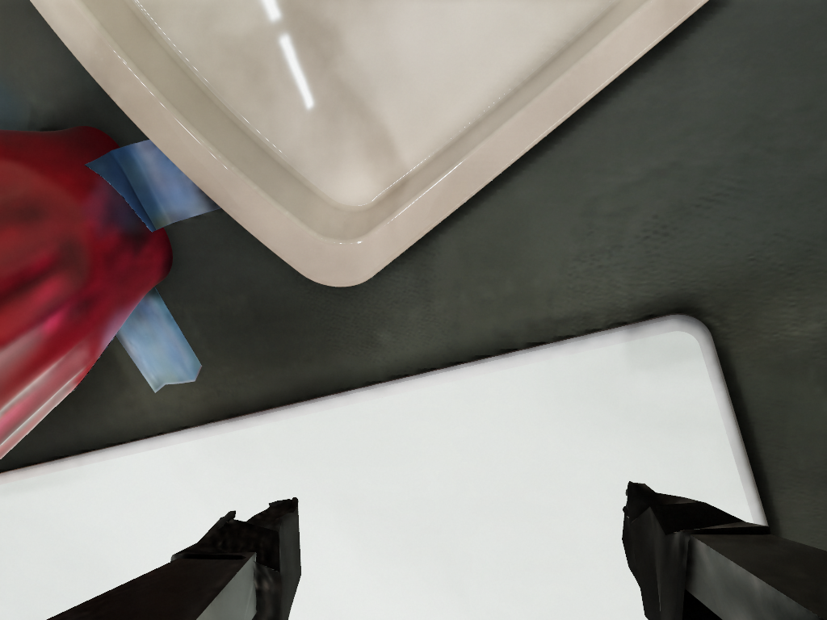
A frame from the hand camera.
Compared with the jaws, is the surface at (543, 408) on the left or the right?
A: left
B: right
B: right
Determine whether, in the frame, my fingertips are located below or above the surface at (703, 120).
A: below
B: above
A: below
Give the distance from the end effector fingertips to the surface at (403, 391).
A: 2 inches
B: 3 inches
B: 3 inches
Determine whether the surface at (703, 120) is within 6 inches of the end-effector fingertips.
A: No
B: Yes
B: Yes
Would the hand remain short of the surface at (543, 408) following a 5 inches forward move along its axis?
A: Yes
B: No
B: No
